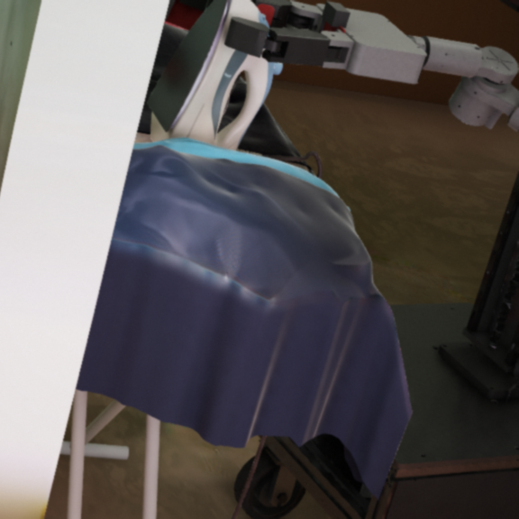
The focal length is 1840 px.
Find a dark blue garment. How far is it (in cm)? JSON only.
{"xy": [316, 346], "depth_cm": 238.2}
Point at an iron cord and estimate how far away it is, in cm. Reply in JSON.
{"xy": [259, 452], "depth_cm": 289.6}
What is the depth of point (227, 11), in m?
2.523
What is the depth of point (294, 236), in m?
2.360
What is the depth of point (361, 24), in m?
2.631
